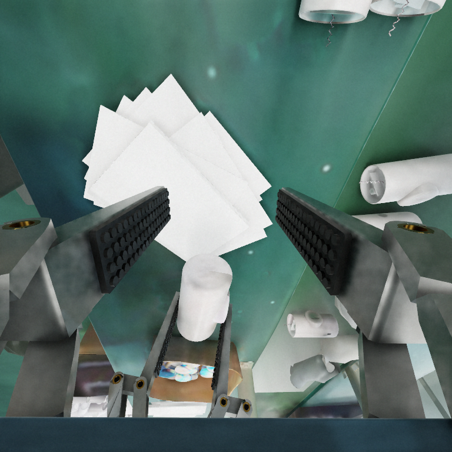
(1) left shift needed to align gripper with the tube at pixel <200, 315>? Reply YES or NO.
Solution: YES.
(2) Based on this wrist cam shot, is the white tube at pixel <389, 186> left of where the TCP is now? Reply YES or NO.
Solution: NO.
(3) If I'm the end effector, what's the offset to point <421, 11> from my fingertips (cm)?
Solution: Right by 14.6 cm, up by 12.8 cm and forward by 6.7 cm.
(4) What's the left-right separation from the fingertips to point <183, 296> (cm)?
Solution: Left by 3.6 cm.
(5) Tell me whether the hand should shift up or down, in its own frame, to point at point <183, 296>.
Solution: Down.
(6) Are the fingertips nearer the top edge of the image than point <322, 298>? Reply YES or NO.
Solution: YES.
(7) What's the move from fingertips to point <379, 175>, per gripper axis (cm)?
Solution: Right by 18.1 cm, up by 0.5 cm and forward by 11.8 cm.
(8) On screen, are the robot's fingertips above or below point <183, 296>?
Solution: Above.
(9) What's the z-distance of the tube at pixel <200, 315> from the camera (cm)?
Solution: Roughly 18.8 cm.
